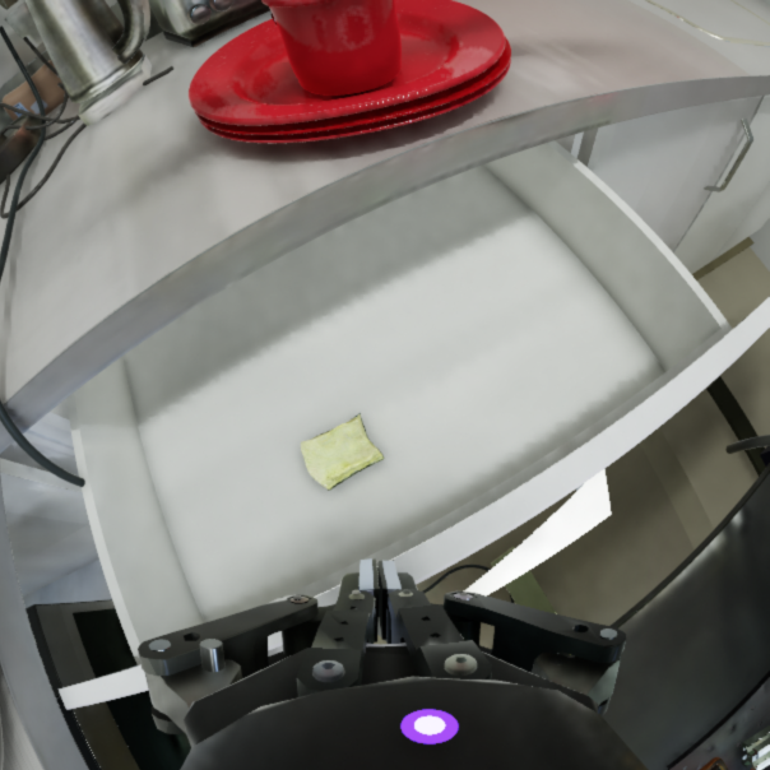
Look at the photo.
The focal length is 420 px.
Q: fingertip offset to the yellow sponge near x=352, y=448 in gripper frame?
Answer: 1 cm to the left, then 5 cm up, then 20 cm forward.
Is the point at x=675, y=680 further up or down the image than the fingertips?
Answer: Down.
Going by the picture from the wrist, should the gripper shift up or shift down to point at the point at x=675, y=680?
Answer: Down.
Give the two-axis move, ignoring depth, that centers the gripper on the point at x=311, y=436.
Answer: 5 cm to the left, then 6 cm up.
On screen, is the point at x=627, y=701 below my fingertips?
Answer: Yes.
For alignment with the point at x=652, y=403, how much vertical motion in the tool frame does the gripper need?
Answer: 8 cm up.
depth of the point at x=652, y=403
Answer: 20 cm.
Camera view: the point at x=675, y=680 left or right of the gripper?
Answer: Right.
